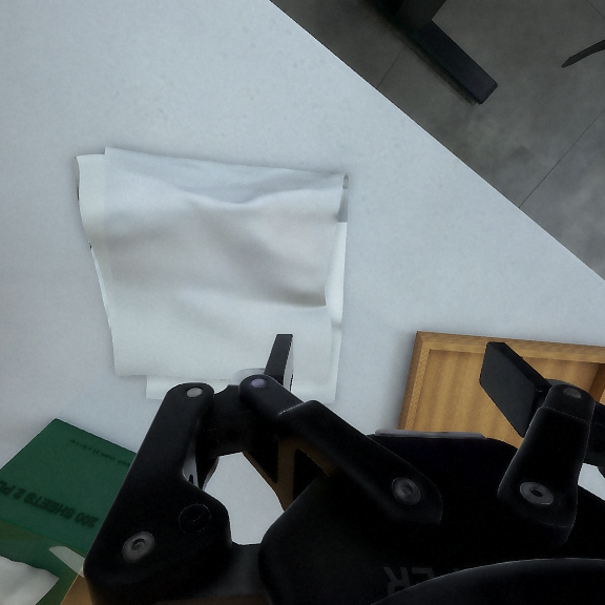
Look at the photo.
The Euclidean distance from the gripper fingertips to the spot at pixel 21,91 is 372 mm.
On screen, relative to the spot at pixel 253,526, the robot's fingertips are higher.
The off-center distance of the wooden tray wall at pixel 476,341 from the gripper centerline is 131 mm to the right.
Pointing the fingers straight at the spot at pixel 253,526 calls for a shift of 119 mm to the left and 369 mm down.
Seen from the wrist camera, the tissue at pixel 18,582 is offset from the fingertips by 300 mm to the left.
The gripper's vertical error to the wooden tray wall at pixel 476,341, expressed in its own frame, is 88 mm down.
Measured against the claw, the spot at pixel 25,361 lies left.
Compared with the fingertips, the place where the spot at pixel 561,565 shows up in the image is lower.
